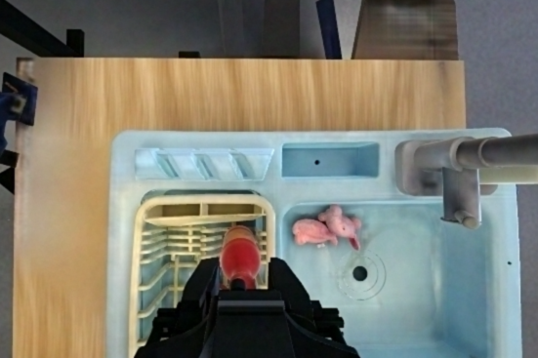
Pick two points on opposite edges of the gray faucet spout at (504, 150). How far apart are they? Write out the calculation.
Actual size ~ 1.8 cm
Edges: (504, 136), (506, 165)
Size in the image = sqrt((506 - 504)**2 + (165 - 136)**2) = 29 px
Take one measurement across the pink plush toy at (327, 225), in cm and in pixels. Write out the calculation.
Actual size ~ 6.7 cm
Edges: (295, 222), (357, 228)
Size in the image = sqrt((357 - 295)**2 + (228 - 222)**2) = 62 px
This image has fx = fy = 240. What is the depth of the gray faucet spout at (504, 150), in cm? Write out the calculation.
Depth = focal length * actual size / size in the image = 240 * 1.8 / 29 = 14.9 cm
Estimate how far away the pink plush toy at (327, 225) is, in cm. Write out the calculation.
Depth = focal length * actual size / size in the image = 240 * 6.7 / 62 = 25.9 cm
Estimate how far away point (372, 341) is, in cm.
27.8
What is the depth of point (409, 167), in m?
0.219
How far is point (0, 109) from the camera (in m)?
0.263
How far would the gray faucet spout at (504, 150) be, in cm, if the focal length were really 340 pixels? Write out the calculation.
Depth = focal length * actual size / size in the image = 340 * 1.8 / 29 = 21.1 cm
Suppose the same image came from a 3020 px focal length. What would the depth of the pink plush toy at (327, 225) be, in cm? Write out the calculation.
Depth = focal length * actual size / size in the image = 3020 * 6.7 / 62 = 326.4 cm
